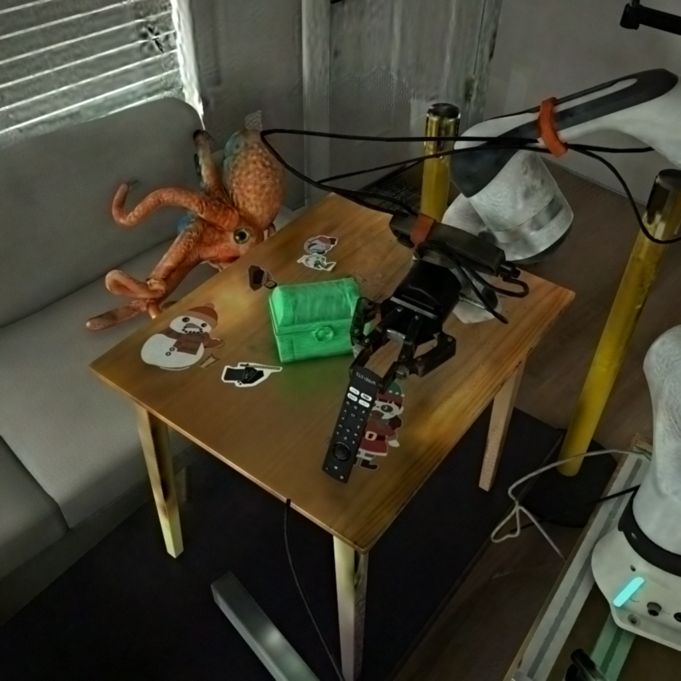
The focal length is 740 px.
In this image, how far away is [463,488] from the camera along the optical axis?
1.58 m

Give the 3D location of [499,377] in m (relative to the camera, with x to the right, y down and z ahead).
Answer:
(0.233, 0.054, 1.089)

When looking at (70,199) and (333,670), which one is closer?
(333,670)

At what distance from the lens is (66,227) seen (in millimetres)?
1890

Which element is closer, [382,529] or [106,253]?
[382,529]

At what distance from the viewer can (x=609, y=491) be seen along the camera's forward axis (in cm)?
115.6

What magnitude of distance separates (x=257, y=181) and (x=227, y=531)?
3.031 ft

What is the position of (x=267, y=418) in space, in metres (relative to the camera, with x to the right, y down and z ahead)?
(-0.101, 0.107, 1.023)

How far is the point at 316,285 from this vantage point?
107.6 cm

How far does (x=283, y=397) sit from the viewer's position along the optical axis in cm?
105.2

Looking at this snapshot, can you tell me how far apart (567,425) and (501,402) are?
96.6cm

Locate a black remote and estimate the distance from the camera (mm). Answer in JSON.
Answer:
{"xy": [366, 379], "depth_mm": 863}

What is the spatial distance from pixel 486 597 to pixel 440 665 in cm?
21.3

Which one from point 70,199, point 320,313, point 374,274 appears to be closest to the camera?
point 320,313

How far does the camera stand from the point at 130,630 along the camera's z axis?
1.34 meters

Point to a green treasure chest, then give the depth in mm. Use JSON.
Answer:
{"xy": [305, 334], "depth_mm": 1069}

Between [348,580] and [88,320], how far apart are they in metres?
1.09

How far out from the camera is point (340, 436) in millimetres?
902

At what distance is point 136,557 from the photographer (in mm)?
1447
